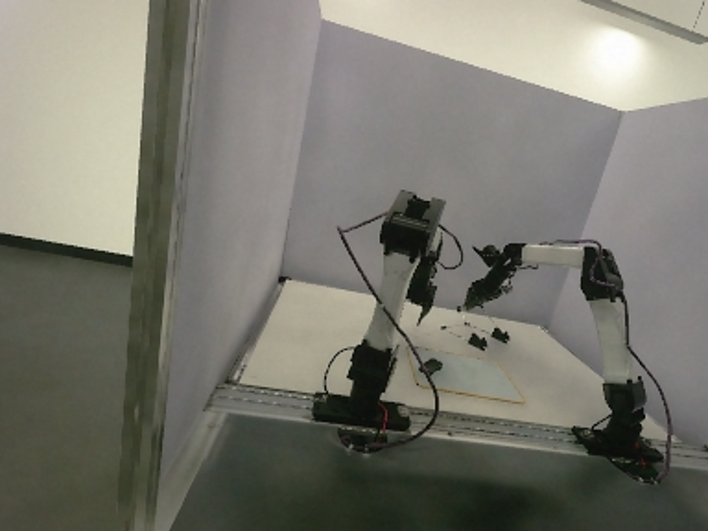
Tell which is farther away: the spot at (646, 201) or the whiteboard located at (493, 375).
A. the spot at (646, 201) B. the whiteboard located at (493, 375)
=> A.
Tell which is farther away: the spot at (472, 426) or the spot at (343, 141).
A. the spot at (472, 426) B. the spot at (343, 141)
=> B.
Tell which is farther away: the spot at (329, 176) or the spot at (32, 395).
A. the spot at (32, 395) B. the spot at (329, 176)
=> A.
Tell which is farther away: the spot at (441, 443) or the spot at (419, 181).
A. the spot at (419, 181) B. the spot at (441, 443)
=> A.
